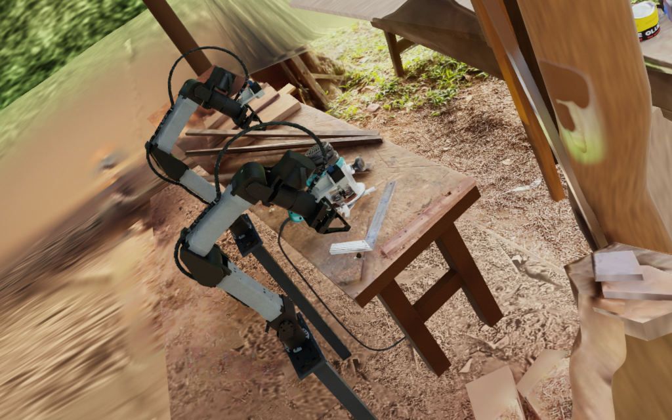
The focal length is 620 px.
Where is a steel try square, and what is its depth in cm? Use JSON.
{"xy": [358, 247], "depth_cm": 184.0}
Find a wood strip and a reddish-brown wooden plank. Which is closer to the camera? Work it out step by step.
Wood strip: at (237, 149), depth ~ 256.4 cm
Reddish-brown wooden plank: at (410, 231), depth ~ 178.0 cm
Comparison: 178.0 < 256.4
Answer: reddish-brown wooden plank
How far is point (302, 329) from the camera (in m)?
1.662
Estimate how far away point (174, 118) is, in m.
1.905
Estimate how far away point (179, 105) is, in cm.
190.2
